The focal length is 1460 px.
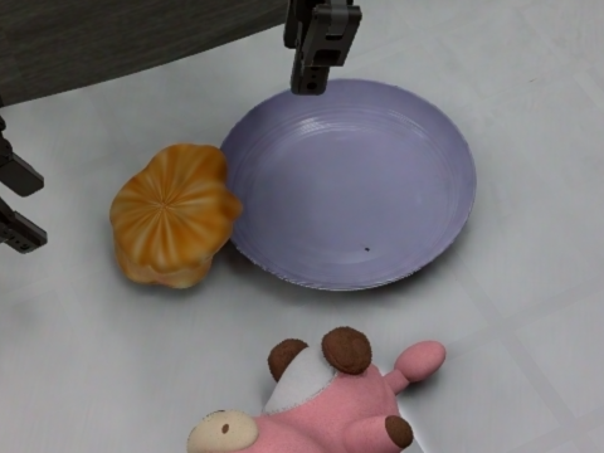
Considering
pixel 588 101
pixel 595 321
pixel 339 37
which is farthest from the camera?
pixel 588 101

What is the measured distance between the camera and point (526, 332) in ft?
3.382

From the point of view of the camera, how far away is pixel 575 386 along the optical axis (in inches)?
39.52

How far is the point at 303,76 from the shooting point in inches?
35.20

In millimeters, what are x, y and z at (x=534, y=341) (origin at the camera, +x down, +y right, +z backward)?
(81, 163, -1026)

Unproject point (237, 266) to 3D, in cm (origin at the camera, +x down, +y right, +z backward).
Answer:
(2.9, -4.8, -107.6)

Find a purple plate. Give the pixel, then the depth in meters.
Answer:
[389,195], 1.100 meters

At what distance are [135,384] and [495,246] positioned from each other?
11.09 inches

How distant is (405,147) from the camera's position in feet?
3.696

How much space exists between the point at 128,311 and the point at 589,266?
1.101ft

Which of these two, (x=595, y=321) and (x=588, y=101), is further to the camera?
(x=588, y=101)

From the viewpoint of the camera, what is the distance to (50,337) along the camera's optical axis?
104.7 cm

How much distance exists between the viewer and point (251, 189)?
111.0cm

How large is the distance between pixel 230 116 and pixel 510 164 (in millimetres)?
223

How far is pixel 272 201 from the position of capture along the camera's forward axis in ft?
3.617

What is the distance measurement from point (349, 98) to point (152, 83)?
16.5 centimetres

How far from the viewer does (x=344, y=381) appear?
3.024ft
